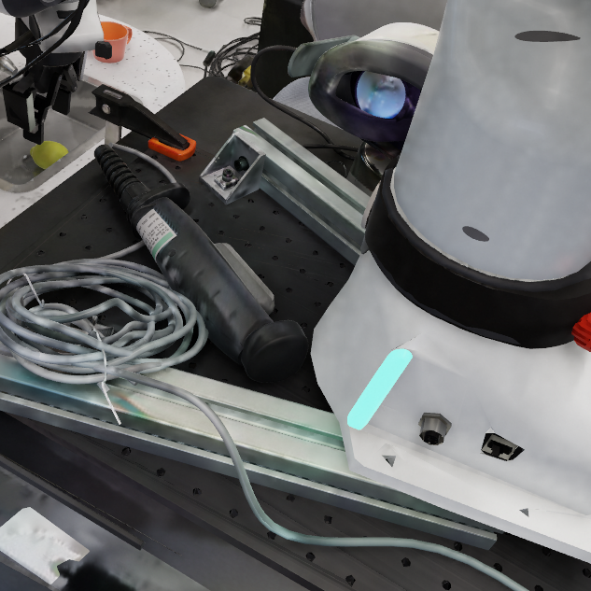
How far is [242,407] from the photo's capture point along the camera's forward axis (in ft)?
1.39

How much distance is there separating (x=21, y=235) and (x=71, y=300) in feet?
0.27

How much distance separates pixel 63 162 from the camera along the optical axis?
83.3 cm

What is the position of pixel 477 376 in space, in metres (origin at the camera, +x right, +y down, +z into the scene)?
(0.093, 0.041, 0.359)

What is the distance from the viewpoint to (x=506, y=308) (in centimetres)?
33.0

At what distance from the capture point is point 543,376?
356mm

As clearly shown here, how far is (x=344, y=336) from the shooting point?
41.7cm

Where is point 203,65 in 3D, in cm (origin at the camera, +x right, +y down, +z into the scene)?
(-28.5, -70.7, 207.9)

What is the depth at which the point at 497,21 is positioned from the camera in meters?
0.28

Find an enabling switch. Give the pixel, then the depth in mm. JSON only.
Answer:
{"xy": [222, 276], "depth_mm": 487}

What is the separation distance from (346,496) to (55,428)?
18.2 cm

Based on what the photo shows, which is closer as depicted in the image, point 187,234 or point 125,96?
point 187,234

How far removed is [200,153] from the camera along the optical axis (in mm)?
641

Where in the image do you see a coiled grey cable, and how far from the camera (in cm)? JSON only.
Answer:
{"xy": [88, 271], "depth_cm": 48.5}

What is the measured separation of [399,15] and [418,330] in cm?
98.6

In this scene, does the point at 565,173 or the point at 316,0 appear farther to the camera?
the point at 316,0

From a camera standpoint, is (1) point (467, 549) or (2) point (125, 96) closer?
(1) point (467, 549)

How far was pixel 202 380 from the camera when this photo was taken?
0.43 meters

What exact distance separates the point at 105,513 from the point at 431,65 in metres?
0.31
